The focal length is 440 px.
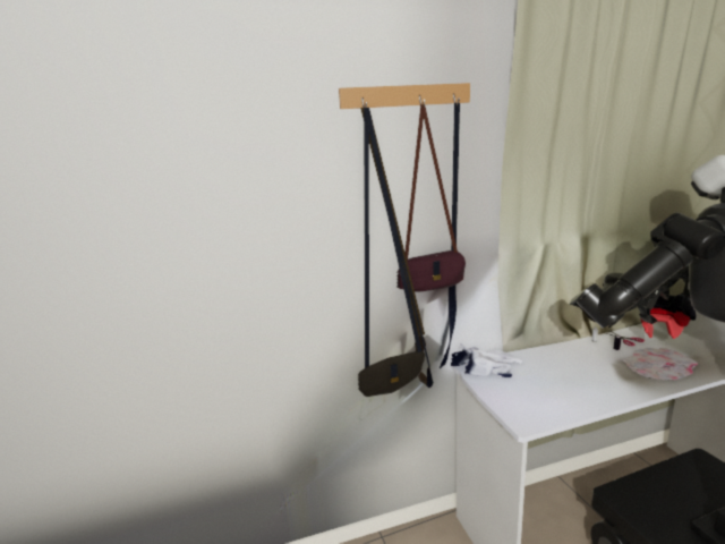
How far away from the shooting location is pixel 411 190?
4.862 ft

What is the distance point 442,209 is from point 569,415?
782 millimetres

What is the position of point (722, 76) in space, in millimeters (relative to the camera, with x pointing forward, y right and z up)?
(1698, 1382, 751)

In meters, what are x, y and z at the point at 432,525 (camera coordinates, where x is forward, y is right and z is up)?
(1.892, 0.298, -1.084)

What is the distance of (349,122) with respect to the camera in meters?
1.381

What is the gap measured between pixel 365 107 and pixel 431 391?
109.9cm

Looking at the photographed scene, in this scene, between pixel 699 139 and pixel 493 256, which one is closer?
pixel 493 256

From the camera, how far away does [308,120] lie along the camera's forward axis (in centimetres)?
134.4

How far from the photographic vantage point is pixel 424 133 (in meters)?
1.459

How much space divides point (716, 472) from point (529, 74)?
1.662 m

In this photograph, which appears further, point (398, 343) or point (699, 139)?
point (699, 139)

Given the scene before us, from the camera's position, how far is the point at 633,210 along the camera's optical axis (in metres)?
1.803

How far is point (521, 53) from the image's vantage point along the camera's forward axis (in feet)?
4.718

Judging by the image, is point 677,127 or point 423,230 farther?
point 677,127

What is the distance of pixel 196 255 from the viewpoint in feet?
4.463

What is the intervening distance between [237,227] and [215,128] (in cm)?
29.3

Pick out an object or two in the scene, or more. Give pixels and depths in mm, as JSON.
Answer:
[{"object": "dark brown hanging bag", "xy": [389, 370], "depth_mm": 1560}, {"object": "white shirt", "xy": [492, 359], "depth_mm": 1664}]

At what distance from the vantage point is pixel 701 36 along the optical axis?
1612mm
